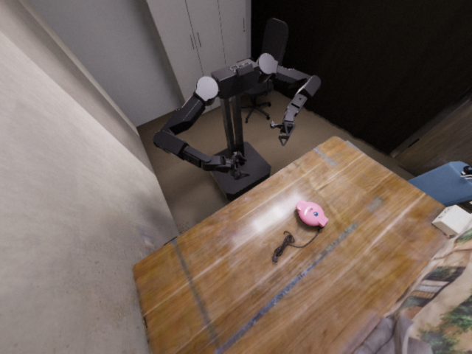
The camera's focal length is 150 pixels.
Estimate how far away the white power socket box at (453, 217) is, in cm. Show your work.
Actual size ≈ 14.8 cm
Edge pixels: (442, 231), (461, 208)
Size in pixels = sqrt((461 - 442)^2 + (231 - 208)^2) = 30 px
Depth = focal length * actual size / size in pixels = 150 * 14.8 / 30 = 74.0 cm
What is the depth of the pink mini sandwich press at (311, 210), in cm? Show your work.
Actual size ≈ 12.2 cm
Edge pixels: (308, 226), (314, 202)
Size in pixels = sqrt((314 - 308)^2 + (226 - 202)^2) = 25 px
Depth = focal length * actual size / size in pixels = 150 * 12.2 / 25 = 73.2 cm
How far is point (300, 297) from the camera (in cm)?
63.2
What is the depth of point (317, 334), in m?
0.572
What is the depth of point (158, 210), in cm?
149.8
